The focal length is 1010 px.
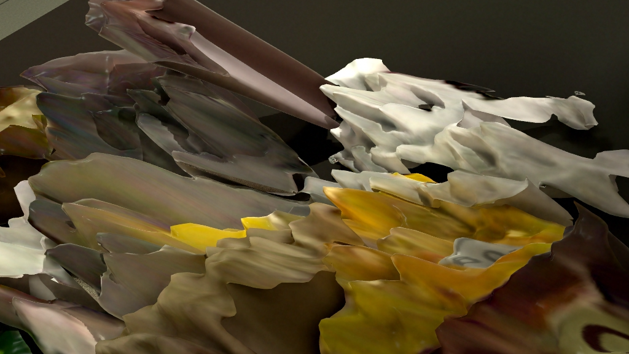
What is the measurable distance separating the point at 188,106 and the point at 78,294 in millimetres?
103

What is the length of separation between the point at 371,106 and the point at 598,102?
136 mm

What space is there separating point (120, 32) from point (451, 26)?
23.5cm

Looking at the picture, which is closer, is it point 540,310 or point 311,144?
point 540,310

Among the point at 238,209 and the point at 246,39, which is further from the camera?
the point at 246,39

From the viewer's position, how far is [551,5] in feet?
2.097

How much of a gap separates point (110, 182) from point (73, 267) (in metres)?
0.061

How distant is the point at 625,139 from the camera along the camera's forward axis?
21.17 inches

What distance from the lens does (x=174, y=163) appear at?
524 mm

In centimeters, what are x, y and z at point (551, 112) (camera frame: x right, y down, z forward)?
(12.7, -3.5, 54.0)

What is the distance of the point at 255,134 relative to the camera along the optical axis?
503 millimetres

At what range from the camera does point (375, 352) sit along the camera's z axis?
1.261ft

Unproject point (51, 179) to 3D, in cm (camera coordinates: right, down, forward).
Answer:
(-11.6, 0.1, 44.6)

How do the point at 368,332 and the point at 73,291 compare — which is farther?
the point at 73,291

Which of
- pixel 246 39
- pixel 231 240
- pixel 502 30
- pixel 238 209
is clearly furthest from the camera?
pixel 502 30

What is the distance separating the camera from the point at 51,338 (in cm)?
41.1

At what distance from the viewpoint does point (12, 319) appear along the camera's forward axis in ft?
1.354

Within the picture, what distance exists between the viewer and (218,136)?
0.492 meters

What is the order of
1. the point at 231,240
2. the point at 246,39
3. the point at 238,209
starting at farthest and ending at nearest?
1. the point at 246,39
2. the point at 238,209
3. the point at 231,240

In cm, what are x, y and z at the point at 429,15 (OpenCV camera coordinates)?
(7.3, -10.3, 64.4)

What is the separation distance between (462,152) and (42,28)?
0.323 m

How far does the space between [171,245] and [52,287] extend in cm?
5.7

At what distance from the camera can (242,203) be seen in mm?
484
